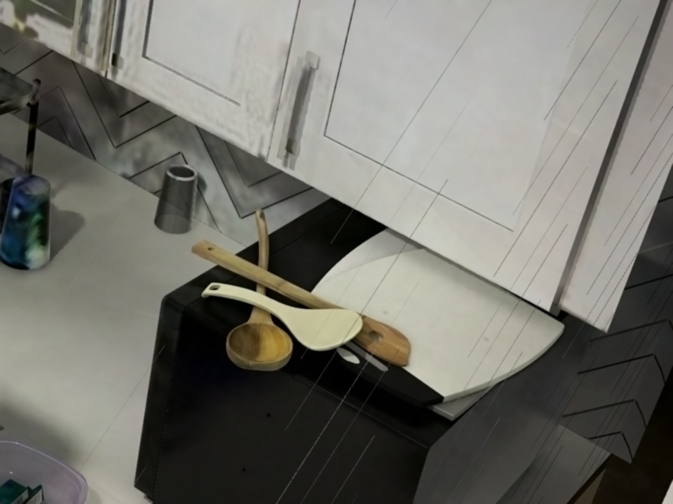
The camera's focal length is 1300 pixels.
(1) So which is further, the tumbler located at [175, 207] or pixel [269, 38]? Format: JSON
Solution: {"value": "tumbler located at [175, 207]"}
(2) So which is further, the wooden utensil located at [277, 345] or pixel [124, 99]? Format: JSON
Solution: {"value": "pixel [124, 99]"}
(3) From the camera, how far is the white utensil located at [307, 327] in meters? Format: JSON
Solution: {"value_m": 1.5}
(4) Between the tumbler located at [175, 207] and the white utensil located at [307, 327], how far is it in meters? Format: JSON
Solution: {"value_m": 0.8}
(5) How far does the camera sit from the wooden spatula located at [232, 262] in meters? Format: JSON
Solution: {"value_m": 1.6}
